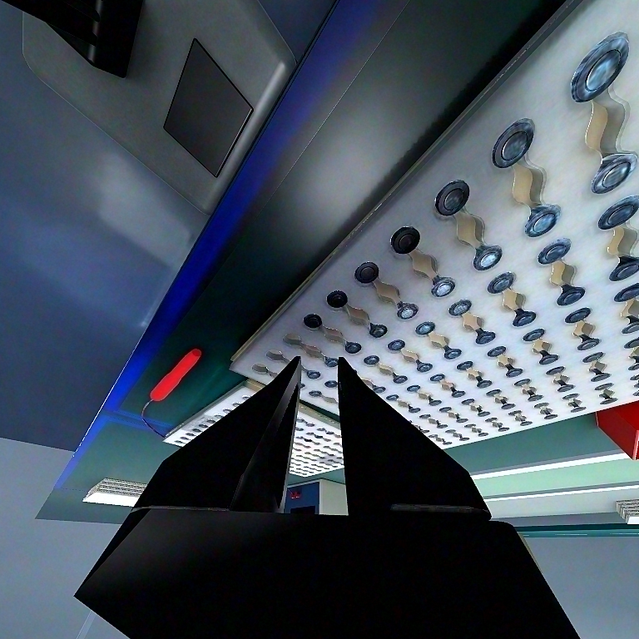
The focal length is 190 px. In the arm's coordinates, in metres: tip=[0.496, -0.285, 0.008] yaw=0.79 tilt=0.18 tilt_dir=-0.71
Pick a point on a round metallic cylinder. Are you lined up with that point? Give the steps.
Round metallic cylinder: pixel (628, 204)
Where the gripper would land: (320, 337)
Gap right in the image: about 0.128 m
Gap up in the image: about 0.081 m
Image right, in the arm's axes = (cos(yaw), sin(yaw)) = (cos(0.79), sin(0.79)) = (0.704, 0.710)
Image up, in the arm's axes = (-sin(yaw), cos(yaw)) = (-0.710, 0.704)
Move = gap right * image right + gap up * image up = 0.128 * (0.704, 0.710) + 0.081 * (-0.710, 0.704) = (0.033, 0.148) m
Target = tip + move = (0.496, -0.285) + (0.033, 0.148) = (0.529, -0.137) m
Length of the move = sqrt(0.033^2 + 0.148^2) = 0.152 m
Lined up (within 0.02 m)? 0.152 >= 0.02, so no
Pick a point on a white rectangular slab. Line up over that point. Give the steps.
White rectangular slab: pixel (549, 166)
Where the gripper would land: (320, 337)
Gap right in the image: about 0.087 m
Gap up in the image: about 0.092 m
Image right, in the arm's axes = (cos(yaw), sin(yaw)) = (cos(0.79), sin(0.79)) = (0.704, 0.710)
Image up, in the arm's axes = (-sin(yaw), cos(yaw)) = (-0.710, 0.704)
Move = gap right * image right + gap up * image up = 0.087 * (0.704, 0.710) + 0.092 * (-0.710, 0.704) = (-0.004, 0.127) m
Target = tip + move = (0.496, -0.285) + (-0.004, 0.127) = (0.492, -0.158) m
Length of the move = sqrt((-0.004)^2 + 0.127^2) = 0.127 m
Lined up to begin with (within 0.02 m)? 0.127 >= 0.02, so no
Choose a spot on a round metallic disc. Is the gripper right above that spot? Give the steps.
Round metallic disc: pixel (505, 150)
Where the gripper would land: (320, 337)
Gap right in the image: about 0.067 m
Gap up in the image: about 0.097 m
Image right, in the arm's axes = (cos(yaw), sin(yaw)) = (cos(0.79), sin(0.79)) = (0.704, 0.710)
Image up, in the arm's axes = (-sin(yaw), cos(yaw)) = (-0.710, 0.704)
Move = gap right * image right + gap up * image up = 0.067 * (0.704, 0.710) + 0.097 * (-0.710, 0.704) = (-0.022, 0.116) m
Target = tip + move = (0.496, -0.285) + (-0.022, 0.116) = (0.474, -0.169) m
Length of the move = sqrt((-0.022)^2 + 0.116^2) = 0.118 m
Lined up (within 0.02 m)? 0.118 >= 0.02, so no
